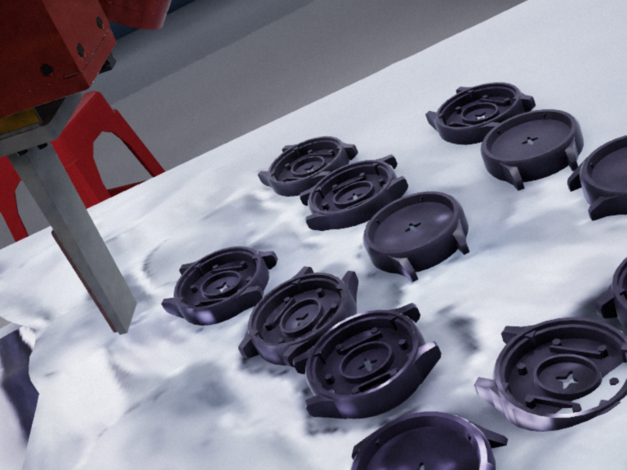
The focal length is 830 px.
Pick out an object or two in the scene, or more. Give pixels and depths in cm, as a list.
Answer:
- watch case (214, 272): 42.7 cm

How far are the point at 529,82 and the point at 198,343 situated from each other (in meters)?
0.234

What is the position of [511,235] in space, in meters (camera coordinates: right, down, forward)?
(0.087, 0.000, 0.366)

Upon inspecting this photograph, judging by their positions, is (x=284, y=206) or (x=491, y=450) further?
(x=284, y=206)

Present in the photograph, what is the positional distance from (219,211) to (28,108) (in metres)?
0.215

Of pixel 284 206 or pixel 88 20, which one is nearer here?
pixel 88 20

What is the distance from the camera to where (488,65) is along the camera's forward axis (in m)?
0.507

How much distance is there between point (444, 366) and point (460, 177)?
12.9 centimetres

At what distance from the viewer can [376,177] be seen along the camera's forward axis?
1.458ft

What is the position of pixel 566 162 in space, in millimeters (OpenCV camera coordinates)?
(118, -34, 390)

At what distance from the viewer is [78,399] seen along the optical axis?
39.3cm

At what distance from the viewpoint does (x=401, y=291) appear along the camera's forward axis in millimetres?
365

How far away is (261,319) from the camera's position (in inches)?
14.81

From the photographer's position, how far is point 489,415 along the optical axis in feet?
0.949

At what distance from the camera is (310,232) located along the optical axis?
1.412 feet

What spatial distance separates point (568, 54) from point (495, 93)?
53 mm

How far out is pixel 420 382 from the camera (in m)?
0.314

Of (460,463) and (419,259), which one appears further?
(419,259)
